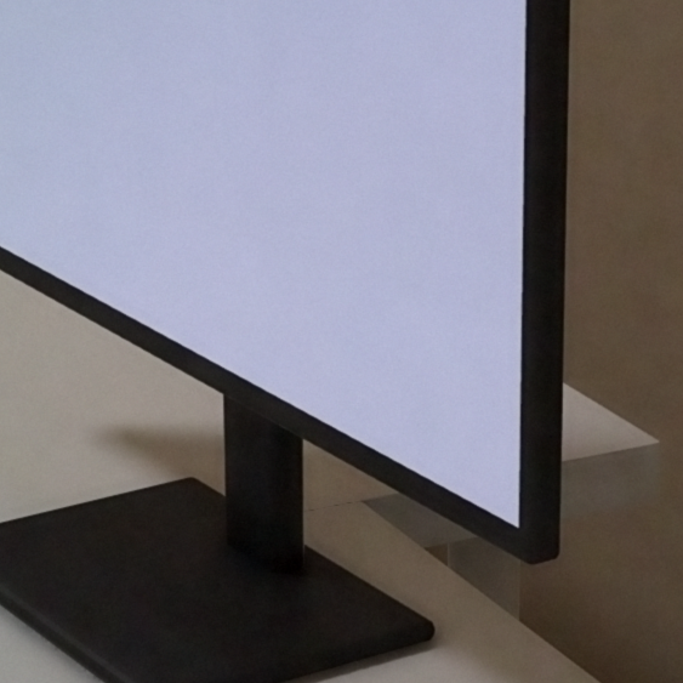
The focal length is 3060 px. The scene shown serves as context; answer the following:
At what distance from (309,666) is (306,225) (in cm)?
20.4

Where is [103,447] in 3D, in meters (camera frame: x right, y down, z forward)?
(-0.126, 0.056, 1.628)

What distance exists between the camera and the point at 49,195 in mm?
1491

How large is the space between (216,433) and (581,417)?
19.9 centimetres

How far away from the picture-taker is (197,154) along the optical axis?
1358mm

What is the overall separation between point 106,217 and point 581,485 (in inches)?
12.68

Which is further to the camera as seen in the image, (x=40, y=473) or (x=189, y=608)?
(x=40, y=473)

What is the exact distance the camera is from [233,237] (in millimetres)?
1345

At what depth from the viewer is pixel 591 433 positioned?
1642mm

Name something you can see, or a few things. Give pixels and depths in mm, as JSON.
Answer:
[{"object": "monitor", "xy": [159, 15], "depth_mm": 1364}]

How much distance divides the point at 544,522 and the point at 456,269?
104 mm

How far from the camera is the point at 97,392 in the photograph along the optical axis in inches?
67.24

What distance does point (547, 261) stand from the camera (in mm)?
1158

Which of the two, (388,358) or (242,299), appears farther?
(242,299)

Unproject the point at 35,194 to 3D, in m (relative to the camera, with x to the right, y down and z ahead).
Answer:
(-0.150, -0.072, 1.503)

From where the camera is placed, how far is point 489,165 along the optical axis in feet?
3.830

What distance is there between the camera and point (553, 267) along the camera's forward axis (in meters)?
1.160

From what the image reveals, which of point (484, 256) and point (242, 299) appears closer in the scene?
point (484, 256)
